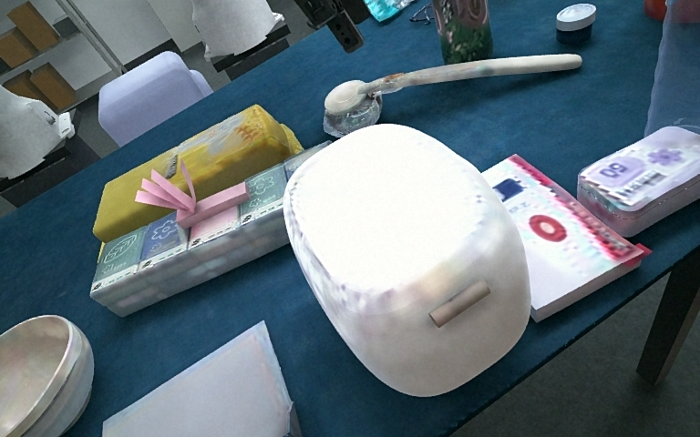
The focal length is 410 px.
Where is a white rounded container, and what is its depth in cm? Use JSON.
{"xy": [398, 269], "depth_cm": 19.1}
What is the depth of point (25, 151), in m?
0.774
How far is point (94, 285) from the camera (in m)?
0.397
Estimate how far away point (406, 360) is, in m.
0.190
